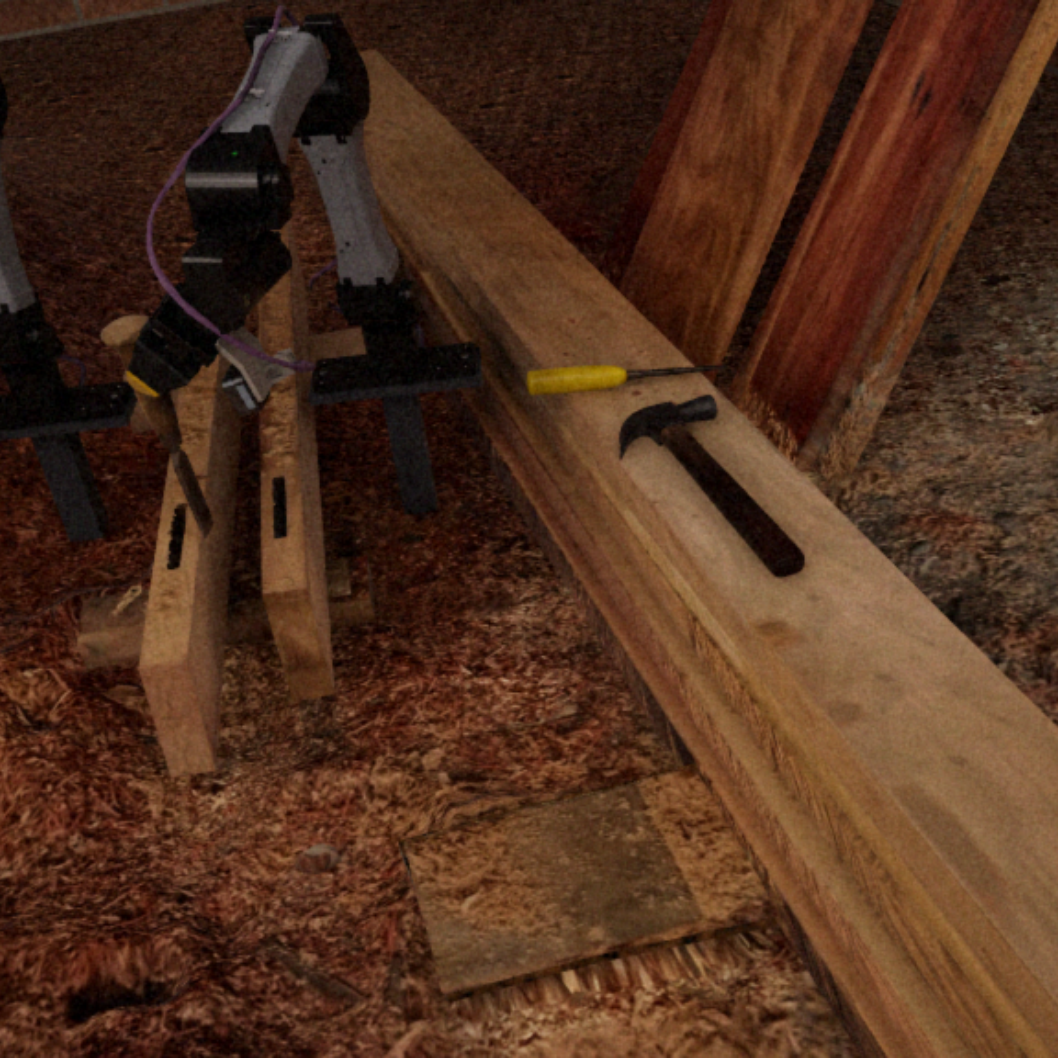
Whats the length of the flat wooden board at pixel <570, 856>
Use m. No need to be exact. Approx. 0.3 meters.
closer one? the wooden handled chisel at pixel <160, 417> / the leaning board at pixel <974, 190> The wooden handled chisel.
